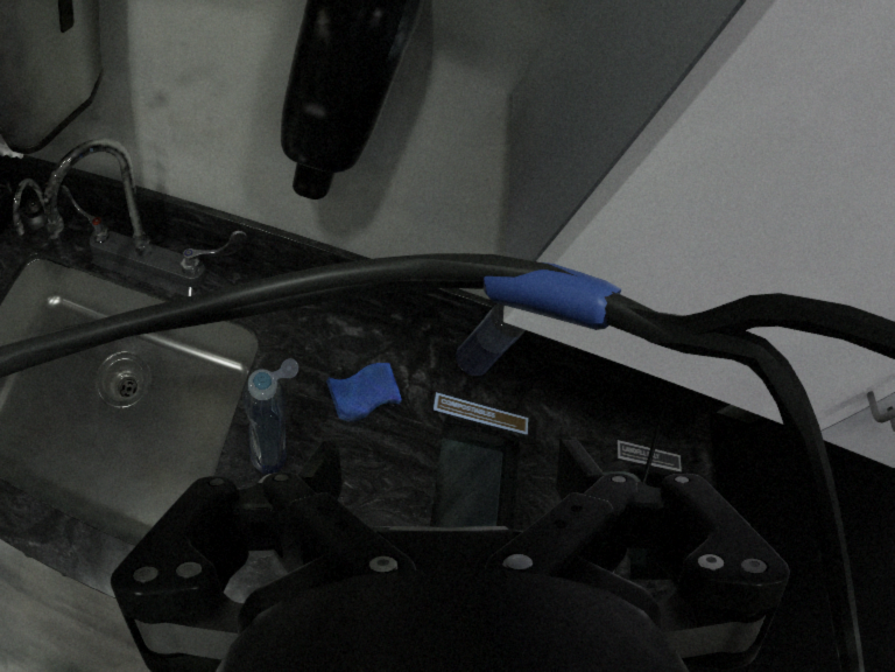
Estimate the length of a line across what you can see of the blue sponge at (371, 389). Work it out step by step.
Real size ≈ 10.9 cm
Opposite edges: (333, 402), (396, 381)
Size in pixels = √((396 - 333)² + (402 - 381)²) = 66 px
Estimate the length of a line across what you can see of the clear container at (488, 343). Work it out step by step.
Real size ≈ 6.2 cm
Opposite edges: (474, 330), (501, 355)
Size in pixels = √((501 - 474)² + (355 - 330)²) = 37 px
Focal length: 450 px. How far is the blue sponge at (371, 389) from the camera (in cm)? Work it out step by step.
Distance from the camera = focal length × real size / size in pixels = 450 × 10.9 / 66 = 74.3 cm
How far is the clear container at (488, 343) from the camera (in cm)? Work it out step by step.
Distance from the camera = focal length × real size / size in pixels = 450 × 6.2 / 37 = 75.4 cm
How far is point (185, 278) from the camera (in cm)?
67.1
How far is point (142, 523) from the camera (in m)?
0.595
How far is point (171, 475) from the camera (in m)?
0.659
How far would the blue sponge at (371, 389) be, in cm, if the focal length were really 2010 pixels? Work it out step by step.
Distance from the camera = focal length × real size / size in pixels = 2010 × 10.9 / 66 = 332.0 cm
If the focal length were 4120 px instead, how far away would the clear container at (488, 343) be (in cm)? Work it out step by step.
Distance from the camera = focal length × real size / size in pixels = 4120 × 6.2 / 37 = 690.4 cm
